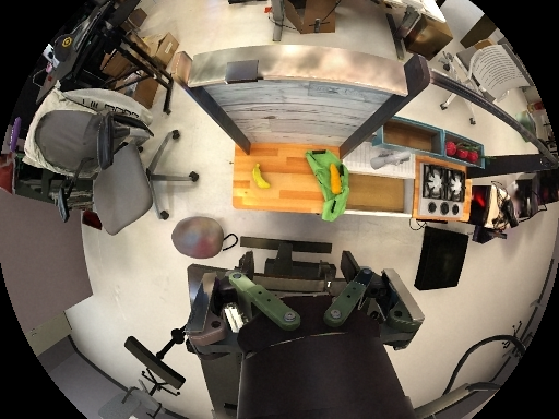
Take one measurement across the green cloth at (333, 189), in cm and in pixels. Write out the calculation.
Actual size ≈ 24.0 cm
Edge pixels: (323, 149), (340, 214)
Size in pixels = √((340 - 323)² + (214 - 149)²) = 67 px
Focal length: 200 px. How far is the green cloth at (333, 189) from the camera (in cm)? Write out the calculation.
Distance = focal length · actual size / size in pixels = 200 · 24.0 / 67 = 71.6 cm
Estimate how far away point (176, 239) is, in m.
1.204
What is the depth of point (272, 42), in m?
1.165
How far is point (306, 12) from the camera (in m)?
0.992
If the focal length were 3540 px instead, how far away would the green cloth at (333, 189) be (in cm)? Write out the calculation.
Distance = focal length · actual size / size in pixels = 3540 · 24.0 / 67 = 1268.1 cm
